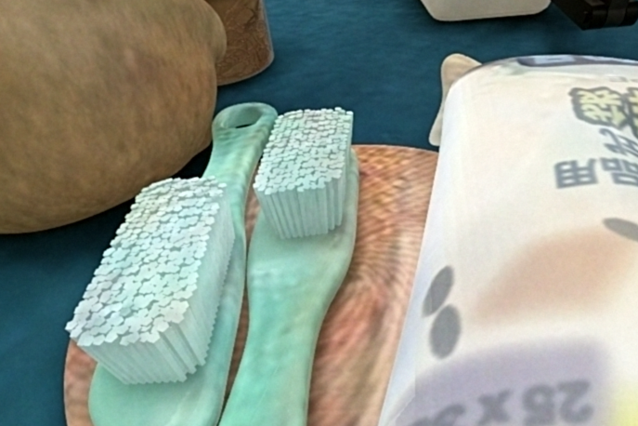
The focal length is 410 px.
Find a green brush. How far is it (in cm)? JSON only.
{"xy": [149, 340], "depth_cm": 7.7}
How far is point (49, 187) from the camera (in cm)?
13.0
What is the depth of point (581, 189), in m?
0.075
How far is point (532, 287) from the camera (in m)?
0.061
